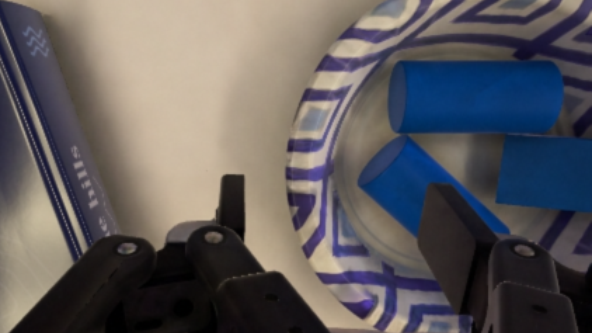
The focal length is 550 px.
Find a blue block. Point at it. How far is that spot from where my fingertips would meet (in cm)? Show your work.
Where the fingertips would meet: pixel (331, 199), depth ~ 16.9 cm
Blue block: pixel (435, 93), depth ~ 21.1 cm
Ahead = object depth - fingertip depth = 21.1 - 16.9 = 4.2 cm
Right of the fingertips ~ 4.8 cm
Down from the fingertips ~ -4.0 cm
Straight-line distance = sqrt(ahead**2 + right**2 + down**2) = sqrt(4.2**2 + 4.8**2 + (-4.0)**2) = 7.5 cm
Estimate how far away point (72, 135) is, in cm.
22.5
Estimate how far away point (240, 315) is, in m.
0.090
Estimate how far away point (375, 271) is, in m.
0.236
